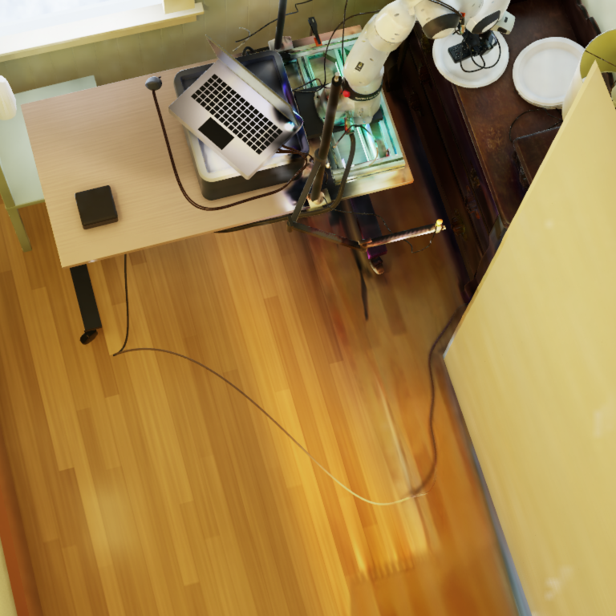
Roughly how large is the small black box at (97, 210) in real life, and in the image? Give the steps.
Actual size ≈ 12.3 cm
Opposite edges: (92, 189), (101, 226)
Size in the image = √((101 - 92)² + (226 - 189)²) = 38 px
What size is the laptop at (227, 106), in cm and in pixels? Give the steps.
Actual size ≈ 35.6 cm
Opposite edges: (196, 80), (278, 150)
Size in the image = √((278 - 196)² + (150 - 80)²) = 108 px
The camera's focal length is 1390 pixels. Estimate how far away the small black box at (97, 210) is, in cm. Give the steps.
Depth = focal length × actual size / size in the image = 1390 × 12.3 / 38 = 449.9 cm
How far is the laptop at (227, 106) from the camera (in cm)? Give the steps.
Depth = focal length × actual size / size in the image = 1390 × 35.6 / 108 = 458.2 cm
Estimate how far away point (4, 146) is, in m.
5.05
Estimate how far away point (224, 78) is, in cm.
446.2
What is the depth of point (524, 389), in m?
4.31
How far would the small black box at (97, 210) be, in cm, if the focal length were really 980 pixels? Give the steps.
Depth = focal length × actual size / size in the image = 980 × 12.3 / 38 = 317.2 cm
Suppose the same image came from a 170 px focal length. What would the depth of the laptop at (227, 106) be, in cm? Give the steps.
Depth = focal length × actual size / size in the image = 170 × 35.6 / 108 = 56.0 cm
